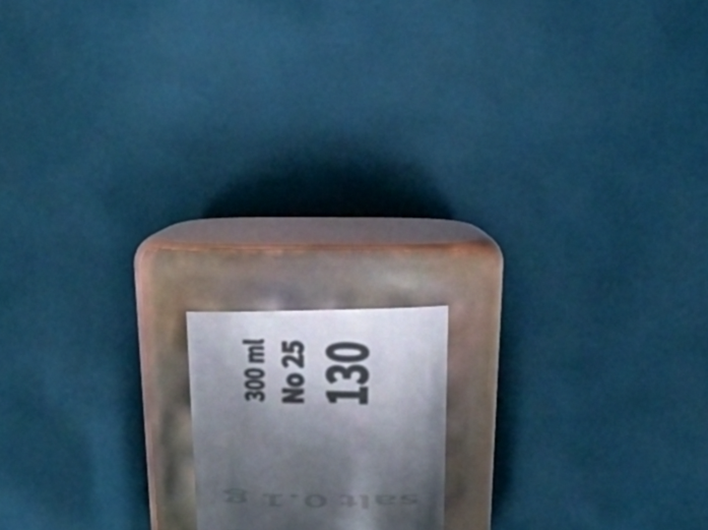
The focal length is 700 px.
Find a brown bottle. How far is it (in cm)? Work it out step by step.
Position in the image: (340, 374)
Opposite edges: (147, 472), (492, 472)
Apparent size = 492 - 147 = 345 px
True size ≈ 5.9 cm
Depth = focal length × true size / apparent size = 700 × 5.9 / 345 = 12.0 cm
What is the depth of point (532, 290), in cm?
15.1
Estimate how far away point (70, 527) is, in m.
0.160
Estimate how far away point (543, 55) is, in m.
0.142
